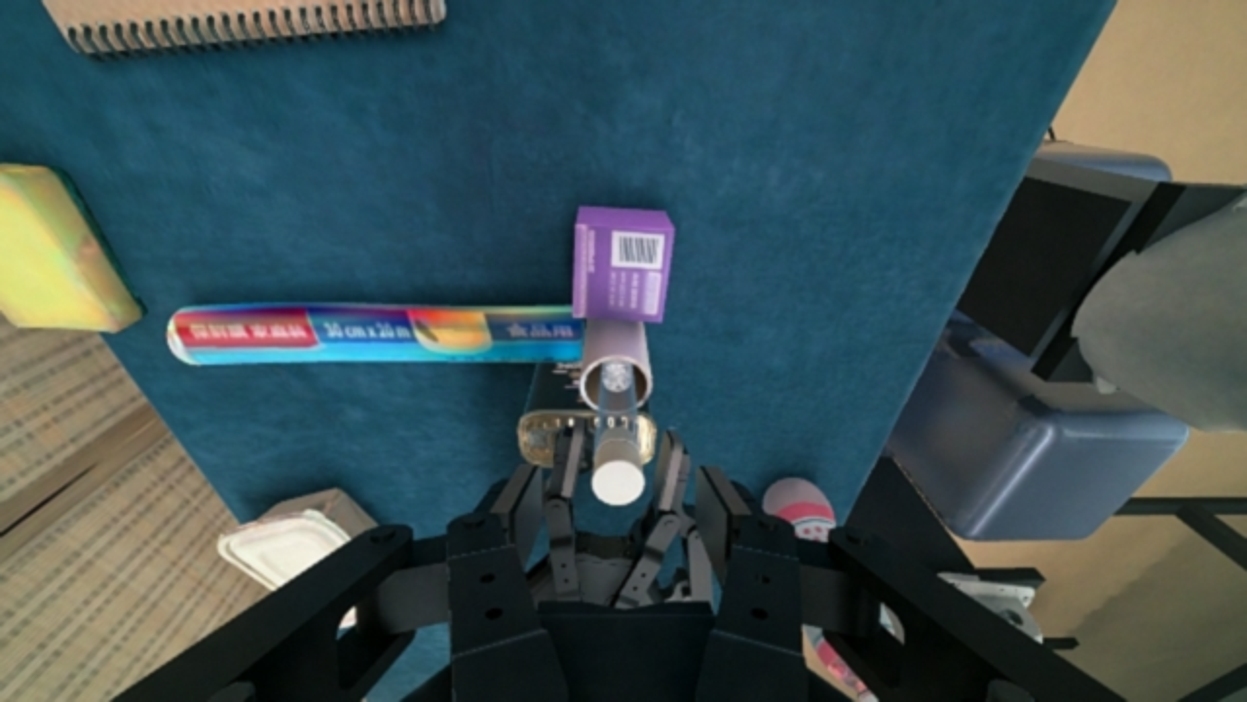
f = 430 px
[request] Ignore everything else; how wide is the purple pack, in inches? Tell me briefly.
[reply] I'd estimate 2.5 inches.
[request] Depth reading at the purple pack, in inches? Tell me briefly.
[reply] The depth is 10.7 inches.
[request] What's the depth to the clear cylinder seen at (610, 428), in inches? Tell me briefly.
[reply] Around 7.3 inches.
